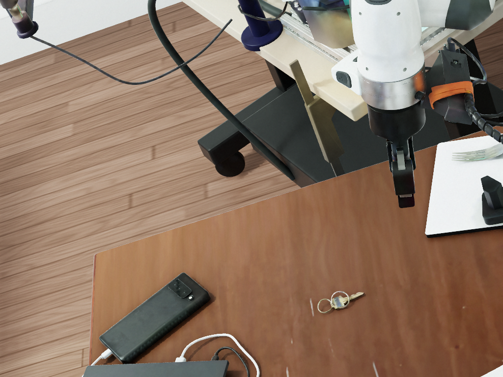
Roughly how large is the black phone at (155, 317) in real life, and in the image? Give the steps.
Physical size ≈ 16.4 cm
Endpoints: (112, 351), (198, 284)
Apparent size = √((198 - 112)² + (351 - 284)²) = 109 px
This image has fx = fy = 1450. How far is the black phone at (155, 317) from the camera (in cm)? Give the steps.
Depth = focal length × physical size / apparent size = 1450 × 16.4 / 109 = 218.2 cm
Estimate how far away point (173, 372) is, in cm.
205.2
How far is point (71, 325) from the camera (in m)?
3.448
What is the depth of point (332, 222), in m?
2.202
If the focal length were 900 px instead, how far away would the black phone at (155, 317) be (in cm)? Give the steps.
Depth = focal length × physical size / apparent size = 900 × 16.4 / 109 = 135.4 cm
